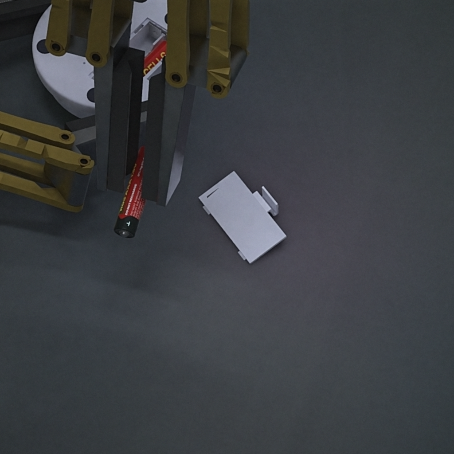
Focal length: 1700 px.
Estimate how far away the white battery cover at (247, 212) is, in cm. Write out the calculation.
Real size ≈ 3.0 cm
Endpoints: (224, 231), (270, 195)
Size in the image = √((270 − 224)² + (231 − 195)²) = 58 px
Distance from the camera = focal length × real size ÷ size in the image = 1700 × 3.0 ÷ 58 = 87.9 cm
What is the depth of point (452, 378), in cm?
82.8
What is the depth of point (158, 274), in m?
0.87
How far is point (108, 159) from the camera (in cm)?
77.0
